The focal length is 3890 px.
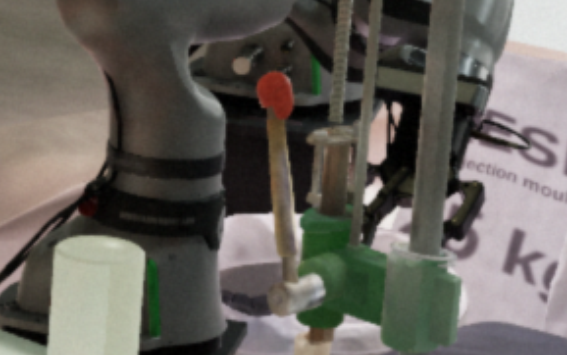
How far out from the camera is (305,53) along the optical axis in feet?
15.100

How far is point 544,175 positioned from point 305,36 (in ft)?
1.509

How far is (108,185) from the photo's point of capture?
3706 mm

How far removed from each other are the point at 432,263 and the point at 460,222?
0.495m

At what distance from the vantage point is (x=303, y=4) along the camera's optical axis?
4072 mm

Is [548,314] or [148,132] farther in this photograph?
[548,314]

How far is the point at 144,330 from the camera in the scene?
371.0 centimetres

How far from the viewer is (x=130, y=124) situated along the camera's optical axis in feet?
12.065

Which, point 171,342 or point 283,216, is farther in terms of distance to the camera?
point 171,342

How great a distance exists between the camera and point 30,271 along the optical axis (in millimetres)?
3736

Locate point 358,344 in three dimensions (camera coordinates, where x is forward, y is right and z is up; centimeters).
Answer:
(400.5, 7.7, -17.2)

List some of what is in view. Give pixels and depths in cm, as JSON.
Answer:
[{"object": "green apparatus", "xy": [412, 285], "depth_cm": 340.6}]

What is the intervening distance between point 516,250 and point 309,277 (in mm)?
1043

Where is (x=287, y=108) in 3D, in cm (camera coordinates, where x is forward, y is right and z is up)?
(338.9, 0.3, 6.0)

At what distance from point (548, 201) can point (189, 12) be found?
0.908 metres

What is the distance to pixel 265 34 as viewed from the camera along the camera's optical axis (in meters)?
4.613

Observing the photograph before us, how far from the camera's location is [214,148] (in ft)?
12.143

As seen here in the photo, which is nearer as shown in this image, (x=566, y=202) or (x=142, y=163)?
(x=142, y=163)
